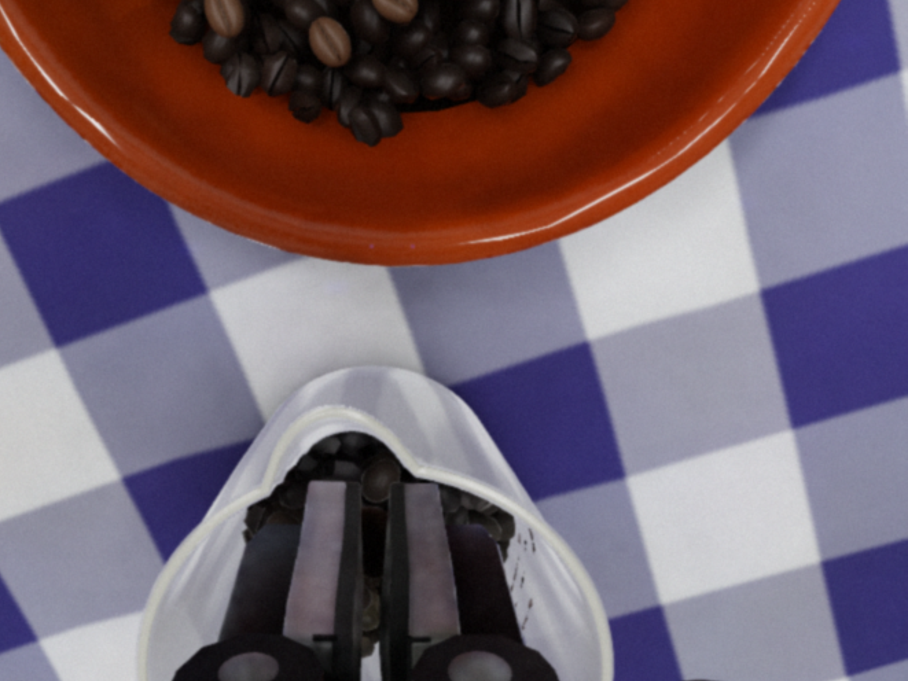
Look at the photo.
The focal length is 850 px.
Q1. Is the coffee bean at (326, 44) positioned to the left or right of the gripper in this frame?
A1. left

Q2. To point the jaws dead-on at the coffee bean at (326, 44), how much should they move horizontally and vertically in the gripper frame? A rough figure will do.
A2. left by 1cm, up by 7cm

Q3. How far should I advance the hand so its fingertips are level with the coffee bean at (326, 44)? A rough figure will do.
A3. 8cm

